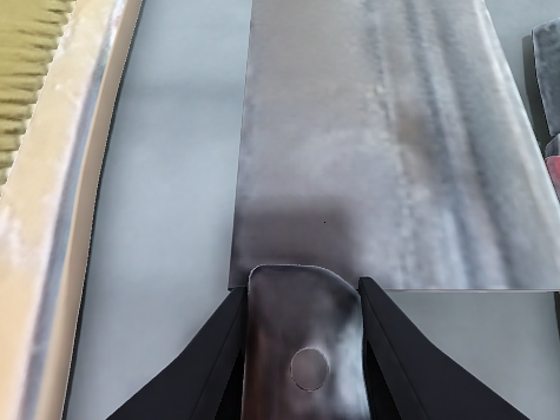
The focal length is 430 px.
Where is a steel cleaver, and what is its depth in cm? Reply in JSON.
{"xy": [327, 196], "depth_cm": 12.5}
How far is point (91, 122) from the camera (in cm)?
19.2
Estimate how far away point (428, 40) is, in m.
0.160
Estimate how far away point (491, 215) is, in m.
0.121
